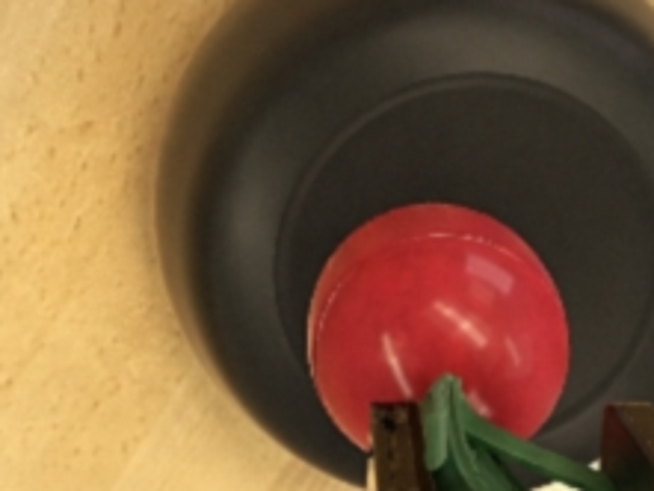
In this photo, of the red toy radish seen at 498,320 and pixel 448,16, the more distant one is pixel 448,16.
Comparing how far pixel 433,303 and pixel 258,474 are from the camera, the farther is pixel 258,474.
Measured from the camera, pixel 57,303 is 0.325 meters away.
